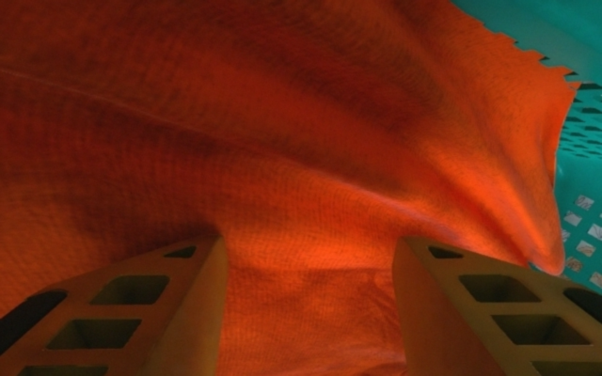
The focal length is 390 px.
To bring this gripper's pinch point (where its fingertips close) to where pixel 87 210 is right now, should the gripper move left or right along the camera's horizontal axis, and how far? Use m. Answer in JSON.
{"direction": "left", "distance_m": 0.041}

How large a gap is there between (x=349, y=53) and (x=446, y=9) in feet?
0.099

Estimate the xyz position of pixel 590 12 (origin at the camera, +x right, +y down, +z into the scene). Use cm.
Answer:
(5.7, -3.4, 7.7)

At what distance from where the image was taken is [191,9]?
6.0 cm

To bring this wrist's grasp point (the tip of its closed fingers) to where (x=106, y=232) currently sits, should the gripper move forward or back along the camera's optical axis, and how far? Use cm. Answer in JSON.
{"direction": "back", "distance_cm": 1.9}

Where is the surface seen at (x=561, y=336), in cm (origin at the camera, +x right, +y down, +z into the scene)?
(3.9, 2.2, 5.9)

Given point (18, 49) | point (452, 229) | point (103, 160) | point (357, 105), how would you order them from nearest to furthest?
point (18, 49)
point (103, 160)
point (357, 105)
point (452, 229)

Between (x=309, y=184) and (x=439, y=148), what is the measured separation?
4.2cm

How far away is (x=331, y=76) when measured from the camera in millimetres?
83

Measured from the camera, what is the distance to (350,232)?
4.55 inches

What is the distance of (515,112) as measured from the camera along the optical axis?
0.123 m

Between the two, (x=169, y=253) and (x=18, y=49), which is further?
(x=169, y=253)

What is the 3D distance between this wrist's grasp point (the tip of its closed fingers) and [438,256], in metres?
0.030

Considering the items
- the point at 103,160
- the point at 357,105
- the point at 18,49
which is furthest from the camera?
the point at 357,105

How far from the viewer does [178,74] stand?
0.062 m

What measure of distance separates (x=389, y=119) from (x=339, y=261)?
4.7 cm

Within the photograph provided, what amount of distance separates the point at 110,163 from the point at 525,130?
126 mm

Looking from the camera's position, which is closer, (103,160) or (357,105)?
(103,160)

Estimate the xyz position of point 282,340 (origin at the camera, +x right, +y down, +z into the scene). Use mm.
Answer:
(-6, 54, 138)

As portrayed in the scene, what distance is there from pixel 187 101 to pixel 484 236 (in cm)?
12.3

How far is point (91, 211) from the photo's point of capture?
0.237 feet

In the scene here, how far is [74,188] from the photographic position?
6.7cm

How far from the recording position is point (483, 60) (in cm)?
10.3

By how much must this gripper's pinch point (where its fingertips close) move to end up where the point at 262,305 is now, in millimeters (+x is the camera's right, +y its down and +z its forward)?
(-14, 21, 25)

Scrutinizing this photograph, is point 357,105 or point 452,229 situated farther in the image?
point 452,229

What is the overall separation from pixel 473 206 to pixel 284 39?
10.4cm

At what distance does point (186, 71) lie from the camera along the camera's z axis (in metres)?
0.063
